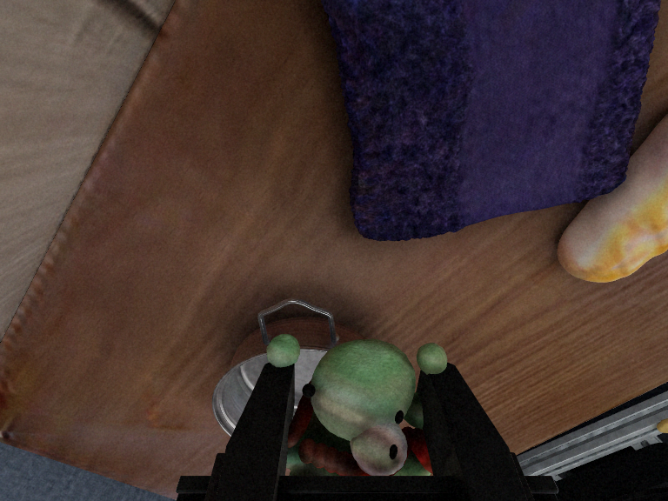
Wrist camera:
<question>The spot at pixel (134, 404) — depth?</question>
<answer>246 mm</answer>
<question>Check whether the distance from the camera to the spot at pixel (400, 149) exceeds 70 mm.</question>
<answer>Yes</answer>
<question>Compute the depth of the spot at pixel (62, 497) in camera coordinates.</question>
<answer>356 mm</answer>
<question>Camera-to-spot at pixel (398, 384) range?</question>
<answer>113 mm</answer>
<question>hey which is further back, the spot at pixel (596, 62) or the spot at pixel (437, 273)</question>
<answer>The spot at pixel (437, 273)</answer>
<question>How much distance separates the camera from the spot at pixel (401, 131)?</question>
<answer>135 mm</answer>
